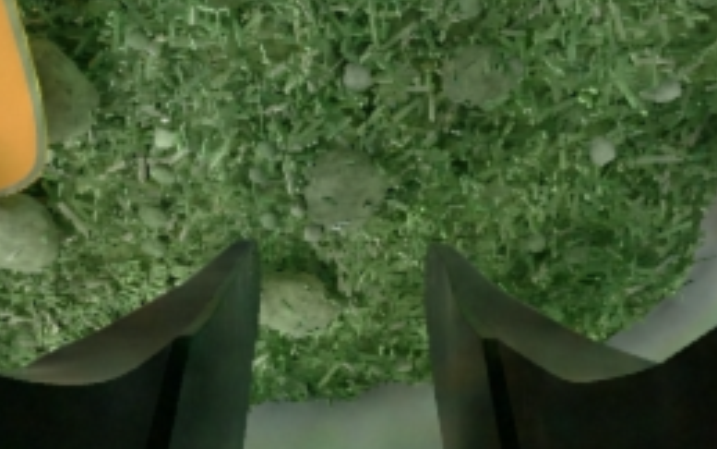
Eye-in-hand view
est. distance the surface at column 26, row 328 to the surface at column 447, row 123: 15.4 centimetres
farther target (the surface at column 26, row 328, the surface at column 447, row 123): the surface at column 26, row 328
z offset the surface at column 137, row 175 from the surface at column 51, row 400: 11.6 centimetres
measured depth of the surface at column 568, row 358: 7.0 centimetres
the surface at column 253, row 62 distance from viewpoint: 14.6 centimetres
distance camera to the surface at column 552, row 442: 6.3 centimetres
